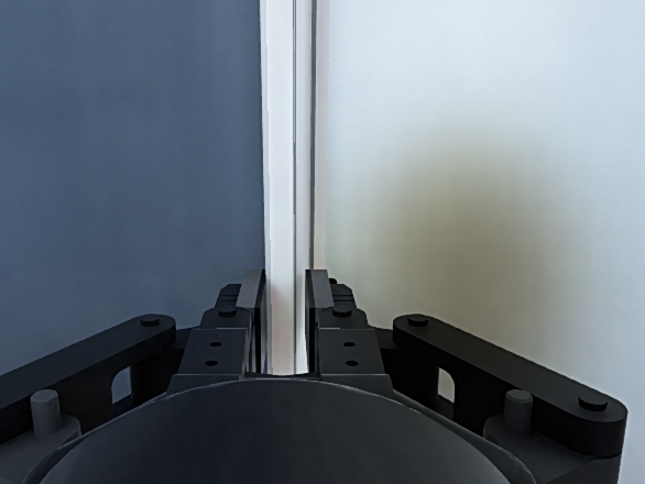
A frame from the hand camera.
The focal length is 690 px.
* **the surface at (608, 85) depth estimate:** 224 mm.
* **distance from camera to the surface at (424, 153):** 222 mm.
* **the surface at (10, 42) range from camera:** 205 mm.
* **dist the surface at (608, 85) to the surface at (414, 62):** 65 mm.
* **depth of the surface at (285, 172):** 190 mm.
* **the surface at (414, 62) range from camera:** 209 mm.
